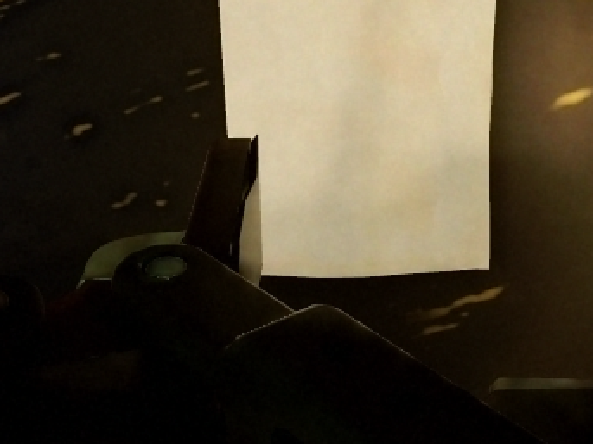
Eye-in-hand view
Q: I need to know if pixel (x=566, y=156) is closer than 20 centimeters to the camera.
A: no
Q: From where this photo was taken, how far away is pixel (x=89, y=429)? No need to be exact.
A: 11 centimeters
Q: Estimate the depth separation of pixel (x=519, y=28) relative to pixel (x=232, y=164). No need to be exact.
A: 16 centimeters
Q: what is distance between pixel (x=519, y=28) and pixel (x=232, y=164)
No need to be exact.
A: 18 centimeters
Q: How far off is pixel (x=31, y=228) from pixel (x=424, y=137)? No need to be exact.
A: 13 centimeters
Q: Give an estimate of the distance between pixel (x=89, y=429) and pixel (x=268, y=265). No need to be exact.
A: 23 centimeters
